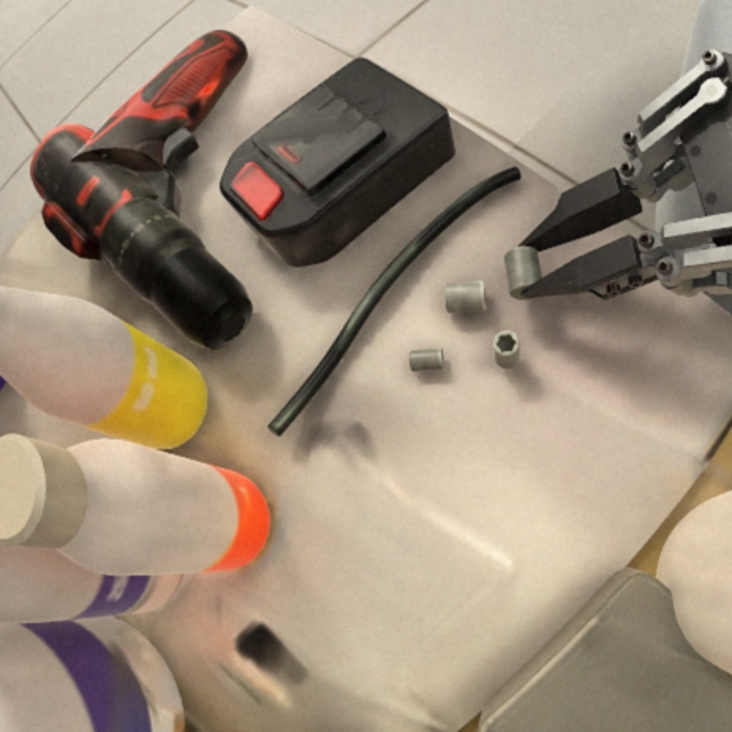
Prompt: For my lab report, what is the width of the black drill battery?
Response: Somewhere near 76 mm.

Prompt: Need to know how long the black drill battery is before moving on.
Response: Somewhere around 110 mm.

Prompt: Estimate depth: the black drill battery.
Response: About 270 mm.

